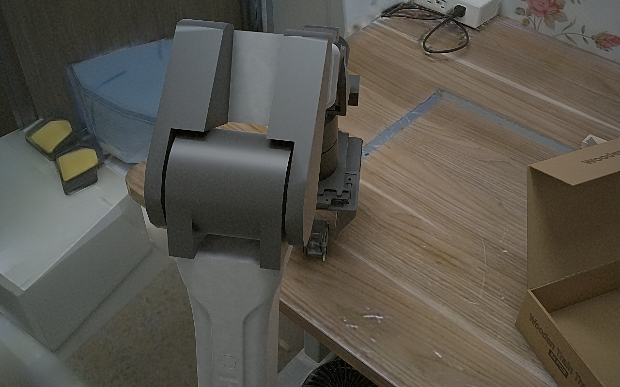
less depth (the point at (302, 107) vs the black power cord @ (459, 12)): The point at (302, 107).
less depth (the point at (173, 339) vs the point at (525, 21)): The point at (525, 21).
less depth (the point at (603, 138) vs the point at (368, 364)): The point at (368, 364).
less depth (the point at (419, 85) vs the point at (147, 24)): The point at (419, 85).
